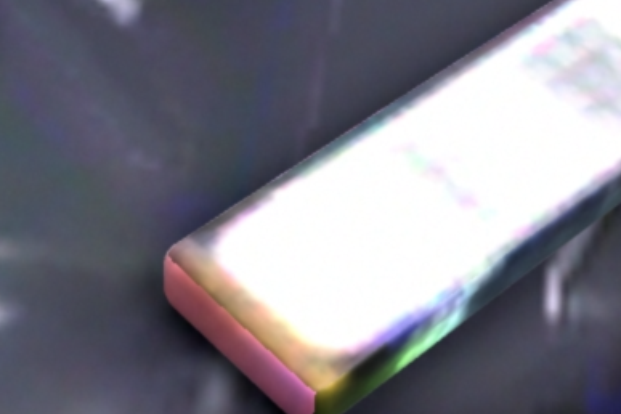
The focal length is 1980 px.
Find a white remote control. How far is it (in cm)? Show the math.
Location: (470, 135)
Endpoints: (417, 86), (545, 258)
Span in the image = √((545 − 417)² + (258 − 86)²) = 214 px
Actual span ≈ 5.5 cm
Depth = focal length × actual span ÷ span in the image = 1980 × 5.5 ÷ 214 = 50.9 cm
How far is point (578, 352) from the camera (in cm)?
47.2
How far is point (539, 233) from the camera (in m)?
0.469
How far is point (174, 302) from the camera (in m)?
0.460
